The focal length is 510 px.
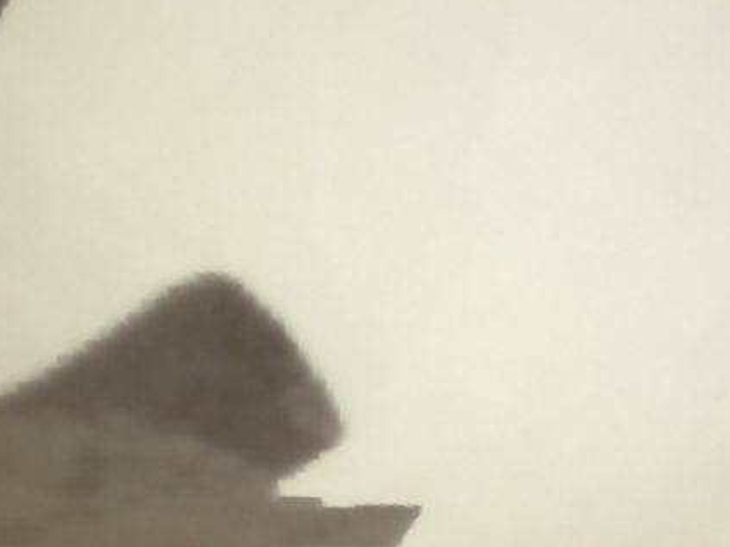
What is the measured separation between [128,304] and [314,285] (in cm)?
5.3

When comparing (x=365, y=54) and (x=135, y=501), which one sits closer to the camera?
(x=365, y=54)

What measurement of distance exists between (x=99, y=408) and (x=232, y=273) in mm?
79

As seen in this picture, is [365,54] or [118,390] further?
[118,390]

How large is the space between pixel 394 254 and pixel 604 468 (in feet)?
0.39

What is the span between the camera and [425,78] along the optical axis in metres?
0.11

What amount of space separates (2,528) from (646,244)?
279 millimetres

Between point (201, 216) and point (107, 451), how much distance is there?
113 millimetres

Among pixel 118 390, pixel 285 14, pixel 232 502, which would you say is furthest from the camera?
pixel 232 502

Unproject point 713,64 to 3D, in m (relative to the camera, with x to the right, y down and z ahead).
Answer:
(0.071, -0.042, 0.097)

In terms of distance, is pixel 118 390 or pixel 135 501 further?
pixel 135 501

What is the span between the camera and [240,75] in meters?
0.11

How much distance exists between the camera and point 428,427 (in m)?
0.17

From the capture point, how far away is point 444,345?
147 mm

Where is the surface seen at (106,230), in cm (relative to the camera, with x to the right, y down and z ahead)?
(-6.3, -1.0, 13.8)

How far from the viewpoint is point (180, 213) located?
133mm

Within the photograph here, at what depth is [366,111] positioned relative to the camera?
0.369 feet

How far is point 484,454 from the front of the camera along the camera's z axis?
6.87 inches

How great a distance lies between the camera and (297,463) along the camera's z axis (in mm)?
188

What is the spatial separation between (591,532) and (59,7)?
239 mm

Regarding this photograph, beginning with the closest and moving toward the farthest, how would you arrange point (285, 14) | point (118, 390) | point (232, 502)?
point (285, 14), point (118, 390), point (232, 502)

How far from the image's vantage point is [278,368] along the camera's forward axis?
16.0cm

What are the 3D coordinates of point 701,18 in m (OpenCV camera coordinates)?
(0.065, -0.049, 0.093)
